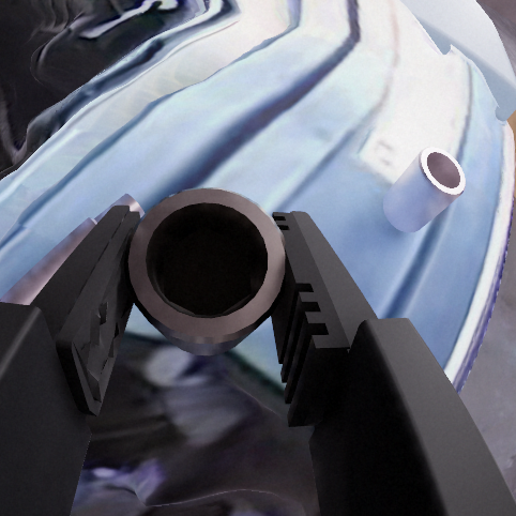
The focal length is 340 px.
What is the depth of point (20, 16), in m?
0.267
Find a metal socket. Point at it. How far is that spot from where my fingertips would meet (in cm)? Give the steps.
Where the fingertips would meet: pixel (208, 244), depth ≈ 6.9 cm
Metal socket: pixel (230, 258), depth ≈ 5.9 cm
Forward = object depth - fingertip depth = 5.9 - 6.9 = -1.0 cm
Right of the fingertips ≈ 0.4 cm
Down from the fingertips ≈ 0.3 cm
Straight-line distance = √(forward² + right² + down²) = √((-1.0)² + 0.4² + 0.3²) = 1.1 cm
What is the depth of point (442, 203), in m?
0.116
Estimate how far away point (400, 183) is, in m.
0.131
